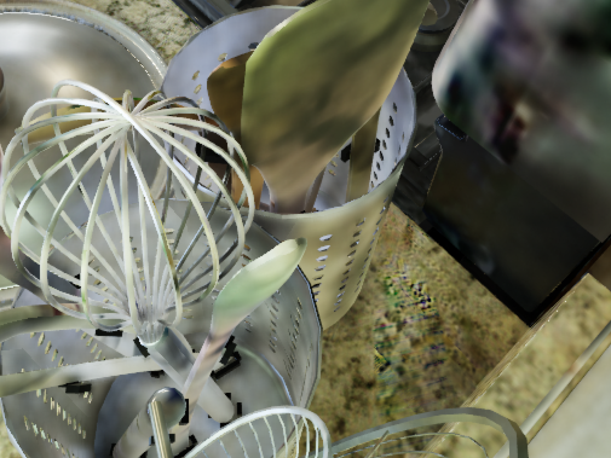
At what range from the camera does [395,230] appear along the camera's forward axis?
499 millimetres

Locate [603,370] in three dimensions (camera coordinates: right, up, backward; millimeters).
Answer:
(135, -63, -322)

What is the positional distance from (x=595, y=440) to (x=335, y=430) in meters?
0.228

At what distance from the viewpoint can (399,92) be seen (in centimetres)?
34.4

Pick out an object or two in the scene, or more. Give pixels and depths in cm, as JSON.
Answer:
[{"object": "whisk", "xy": [161, 336], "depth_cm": 29.1}, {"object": "spatula", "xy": [304, 77], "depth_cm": 21.4}]

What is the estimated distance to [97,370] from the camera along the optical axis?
292mm

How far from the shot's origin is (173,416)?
0.834 feet

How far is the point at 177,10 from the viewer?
579 millimetres

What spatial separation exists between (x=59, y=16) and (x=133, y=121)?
1.427ft

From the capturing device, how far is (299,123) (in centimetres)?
24.2

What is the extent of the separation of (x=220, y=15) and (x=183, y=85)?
0.727ft

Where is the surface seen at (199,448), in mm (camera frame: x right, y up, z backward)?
(-34, -70, -233)

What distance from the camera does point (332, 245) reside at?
33.4cm

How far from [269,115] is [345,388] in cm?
26.6

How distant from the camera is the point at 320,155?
0.922 feet
